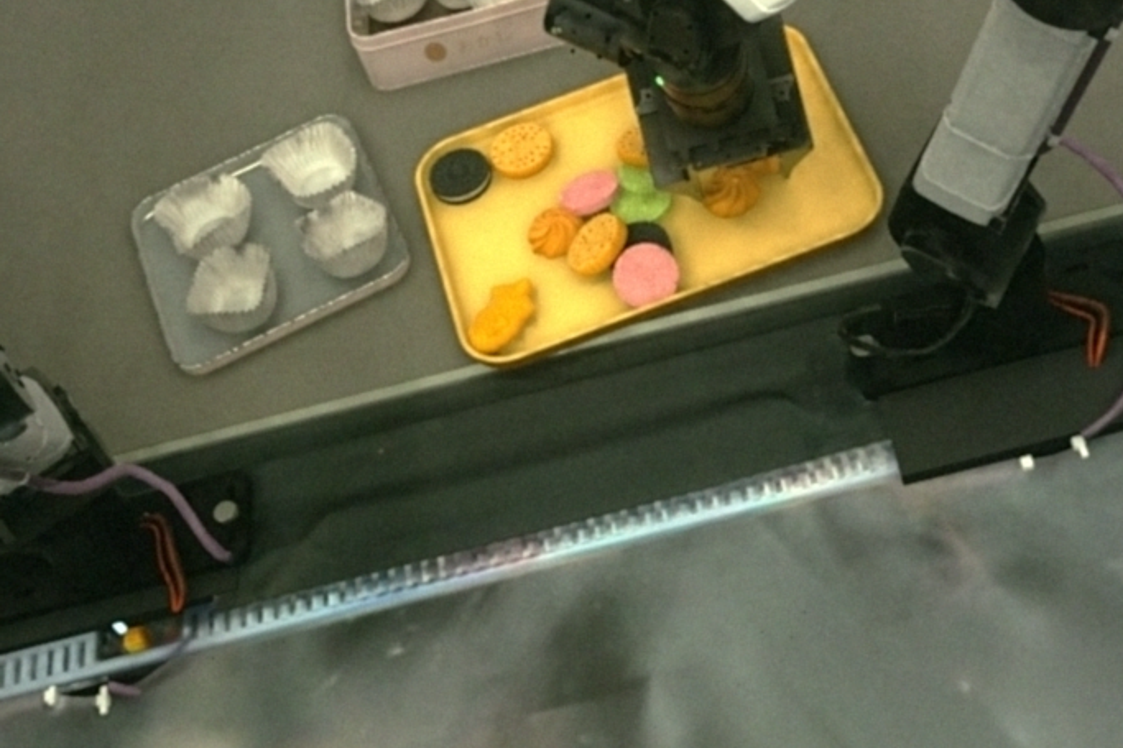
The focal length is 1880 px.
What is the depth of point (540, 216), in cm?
133.3
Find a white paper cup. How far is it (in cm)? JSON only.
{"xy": [217, 285], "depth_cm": 137.3}
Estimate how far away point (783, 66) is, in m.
1.244
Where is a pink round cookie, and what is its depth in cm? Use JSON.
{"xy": [646, 281], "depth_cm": 127.6}
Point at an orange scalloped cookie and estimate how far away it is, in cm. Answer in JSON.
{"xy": [735, 193], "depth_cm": 130.6}
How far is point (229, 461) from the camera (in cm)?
129.9
